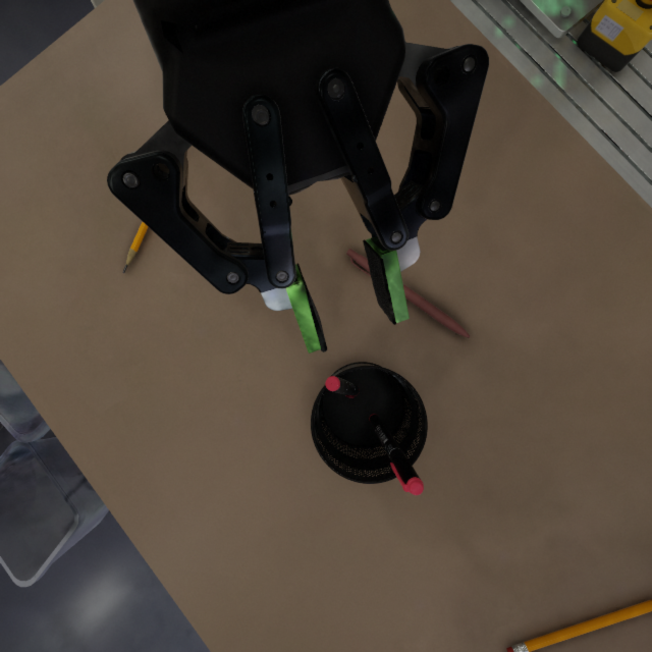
Q: Based on this photo, what's the distance between the spot at pixel (178, 54) and the dusty pink pen located at (412, 295)?
A: That's roughly 11.0 in.
Q: What distance separates the yellow pencil located at (582, 626) from the camera?
A: 12.9 in from the camera.
Q: Who's closer to the camera, the spot at pixel (136, 497) or the black pen located at (380, 426)?
A: The nearer one is the black pen located at (380, 426).
Q: Need depth of the spot at pixel (59, 582) from the camera.
A: I'd estimate 49.0 in.
Q: Quick sanity check: the spot at pixel (115, 214) more than 7.8 in out from the camera?
A: yes
